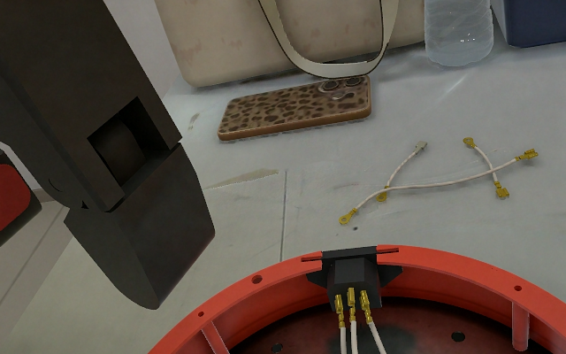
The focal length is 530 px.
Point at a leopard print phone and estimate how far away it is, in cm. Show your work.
Position in the image: (321, 103)
Edges: (221, 120), (371, 95)
Span in pixels = sqrt((371 - 221)**2 + (120 - 95)**2) = 152 px
Real span ~ 15.1 cm
Distance from the camera = focal length * real span / span in pixels = 530 * 15.1 / 152 = 52.7 cm
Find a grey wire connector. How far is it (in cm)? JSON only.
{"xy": [420, 146], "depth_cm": 42.4}
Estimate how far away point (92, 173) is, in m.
0.16
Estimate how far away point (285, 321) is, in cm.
28.8
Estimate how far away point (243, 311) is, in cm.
27.5
